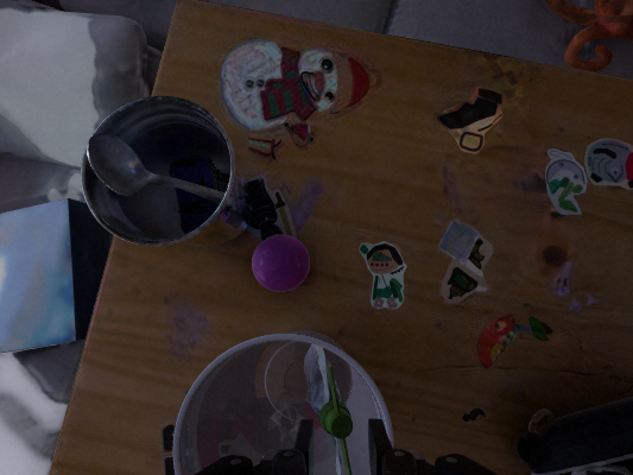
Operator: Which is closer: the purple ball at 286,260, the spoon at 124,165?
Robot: the spoon
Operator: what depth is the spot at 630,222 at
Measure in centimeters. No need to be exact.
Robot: 34 cm
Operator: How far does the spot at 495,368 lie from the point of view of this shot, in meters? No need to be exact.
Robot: 0.33 m
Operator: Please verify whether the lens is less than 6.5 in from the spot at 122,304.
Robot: no
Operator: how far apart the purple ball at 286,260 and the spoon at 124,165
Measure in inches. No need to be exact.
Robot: 5 in
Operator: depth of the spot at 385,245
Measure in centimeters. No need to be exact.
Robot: 35 cm
